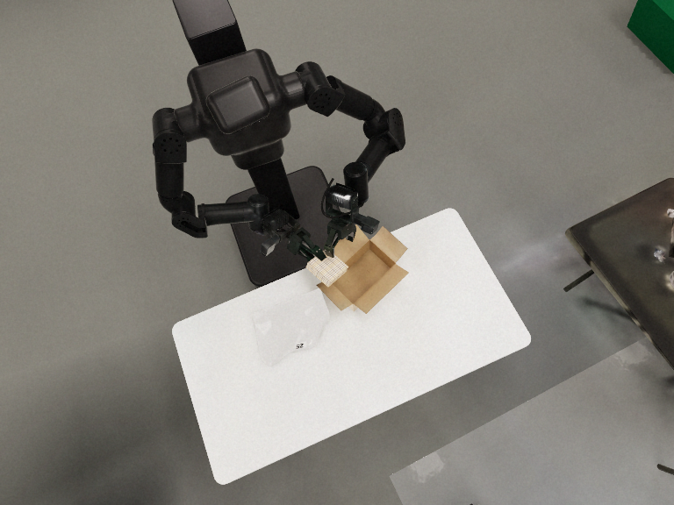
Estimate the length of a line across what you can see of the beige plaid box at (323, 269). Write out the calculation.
True span ≈ 10.5 cm
Endpoints: (316, 277), (337, 256)
Span in the image = sqrt((337 - 316)^2 + (277 - 256)^2) = 30 px
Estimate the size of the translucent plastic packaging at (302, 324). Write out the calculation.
True span ≈ 28.1 cm
Endpoints: (257, 341), (329, 314)
Span in the image = sqrt((329 - 257)^2 + (341 - 314)^2) = 77 px
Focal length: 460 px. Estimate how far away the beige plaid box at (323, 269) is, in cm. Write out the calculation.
Depth = focal length * true span / span in the image = 460 * 10.5 / 30 = 161.0 cm
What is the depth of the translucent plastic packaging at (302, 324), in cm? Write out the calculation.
Depth = focal length * true span / span in the image = 460 * 28.1 / 77 = 167.9 cm
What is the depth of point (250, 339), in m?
1.700
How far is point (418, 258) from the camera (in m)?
1.772
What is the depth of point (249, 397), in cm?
162.6
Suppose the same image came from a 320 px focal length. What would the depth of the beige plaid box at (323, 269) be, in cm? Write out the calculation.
Depth = focal length * true span / span in the image = 320 * 10.5 / 30 = 112.0 cm
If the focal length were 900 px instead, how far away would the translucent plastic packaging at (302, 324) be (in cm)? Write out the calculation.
Depth = focal length * true span / span in the image = 900 * 28.1 / 77 = 328.4 cm
